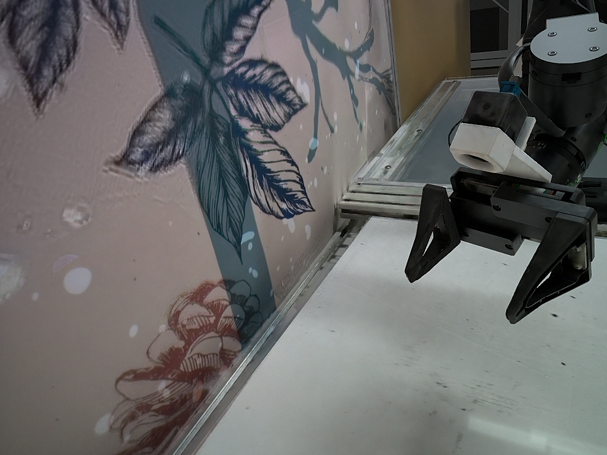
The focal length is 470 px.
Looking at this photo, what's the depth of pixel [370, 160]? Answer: 94.9 centimetres.
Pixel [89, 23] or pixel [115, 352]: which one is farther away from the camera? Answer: Pixel [115, 352].
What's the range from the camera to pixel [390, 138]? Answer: 101.3 centimetres.
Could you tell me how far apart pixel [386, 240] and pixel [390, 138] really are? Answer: 40.4 centimetres.
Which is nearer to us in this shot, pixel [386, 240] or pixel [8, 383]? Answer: Pixel [8, 383].
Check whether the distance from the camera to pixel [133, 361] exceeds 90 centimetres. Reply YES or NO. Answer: NO.
